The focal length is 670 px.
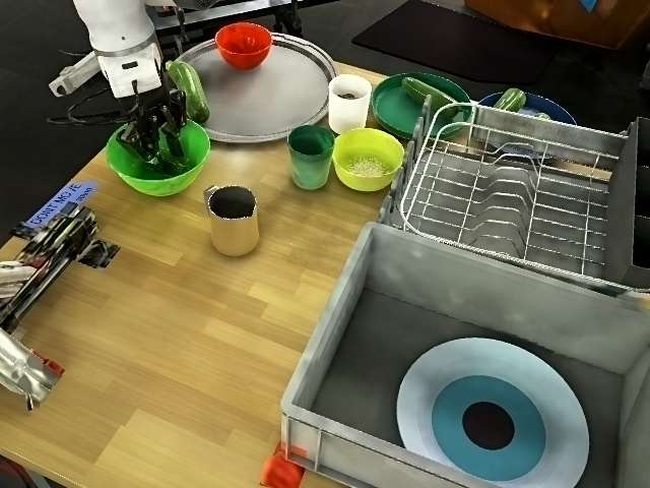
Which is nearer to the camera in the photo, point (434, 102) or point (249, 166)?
point (249, 166)

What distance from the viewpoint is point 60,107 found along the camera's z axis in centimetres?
239.2

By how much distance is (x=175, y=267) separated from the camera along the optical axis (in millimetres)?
969

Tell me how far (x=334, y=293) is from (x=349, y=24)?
227.0 centimetres

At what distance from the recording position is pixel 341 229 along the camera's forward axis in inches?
40.65

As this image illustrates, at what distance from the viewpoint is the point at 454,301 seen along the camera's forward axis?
0.903 metres

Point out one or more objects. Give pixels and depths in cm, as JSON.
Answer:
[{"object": "yellow bowl", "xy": [347, 146], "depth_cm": 112.9}, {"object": "red bowl", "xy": [231, 44], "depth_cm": 131.1}, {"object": "metal pitcher", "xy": [242, 215], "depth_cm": 101.0}, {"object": "grey dish rack", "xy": [489, 125], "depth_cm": 107.3}, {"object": "dark green cup", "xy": [318, 145], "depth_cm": 108.7}, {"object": "large zucchini", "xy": [184, 77], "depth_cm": 119.9}]

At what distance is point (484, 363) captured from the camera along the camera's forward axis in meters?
0.869

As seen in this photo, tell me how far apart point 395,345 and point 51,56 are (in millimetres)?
2233

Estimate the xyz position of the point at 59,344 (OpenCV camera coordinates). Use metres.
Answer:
(-0.349, 0.132, 0.877)

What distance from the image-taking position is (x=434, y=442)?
0.800m

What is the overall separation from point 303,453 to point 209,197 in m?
0.379

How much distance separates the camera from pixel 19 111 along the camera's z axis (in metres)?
2.367

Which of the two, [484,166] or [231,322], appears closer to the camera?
[231,322]

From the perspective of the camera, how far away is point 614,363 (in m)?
0.867

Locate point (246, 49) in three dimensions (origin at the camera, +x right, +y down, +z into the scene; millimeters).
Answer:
(-156, -386, 1323)

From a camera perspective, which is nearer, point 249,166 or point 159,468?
point 159,468

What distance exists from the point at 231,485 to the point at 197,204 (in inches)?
17.93
